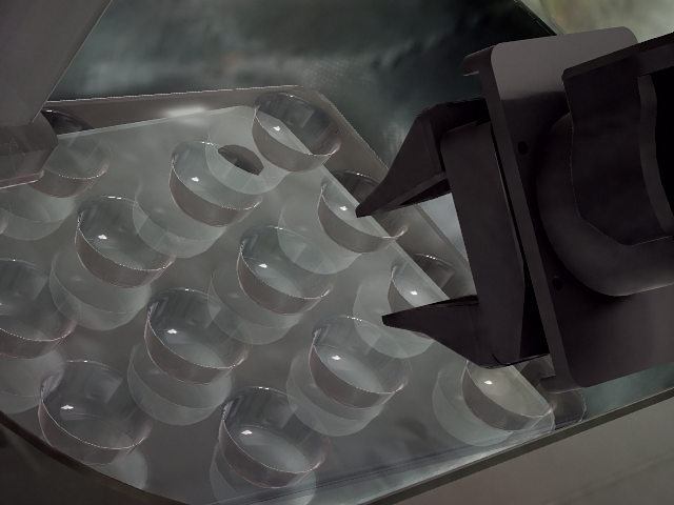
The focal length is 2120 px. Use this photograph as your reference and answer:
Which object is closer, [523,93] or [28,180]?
[28,180]

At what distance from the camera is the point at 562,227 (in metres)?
0.601

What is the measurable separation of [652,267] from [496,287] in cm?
5.0

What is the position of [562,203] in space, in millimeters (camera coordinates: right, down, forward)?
(64, -14, 599)

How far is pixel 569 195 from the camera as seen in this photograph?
59.7 centimetres

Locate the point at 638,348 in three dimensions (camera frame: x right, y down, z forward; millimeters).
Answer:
(89, 28, 622)

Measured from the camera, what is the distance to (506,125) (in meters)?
0.605

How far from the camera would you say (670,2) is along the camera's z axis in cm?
94.9

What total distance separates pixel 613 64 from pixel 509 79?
0.134ft

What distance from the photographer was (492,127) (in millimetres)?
609

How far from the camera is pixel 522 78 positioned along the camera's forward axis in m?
0.612

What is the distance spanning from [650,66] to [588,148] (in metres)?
0.030

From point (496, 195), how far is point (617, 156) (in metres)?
0.050

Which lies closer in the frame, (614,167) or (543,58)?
(614,167)

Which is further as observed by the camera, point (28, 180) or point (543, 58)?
point (543, 58)

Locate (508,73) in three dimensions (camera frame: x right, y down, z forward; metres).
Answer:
(0.049, -0.052, 0.609)

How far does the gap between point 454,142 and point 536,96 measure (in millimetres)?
27

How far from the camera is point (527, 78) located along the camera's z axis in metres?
0.614

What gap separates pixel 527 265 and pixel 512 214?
0.018 metres

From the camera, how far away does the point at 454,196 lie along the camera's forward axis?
623 mm

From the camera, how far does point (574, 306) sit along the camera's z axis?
23.95 inches
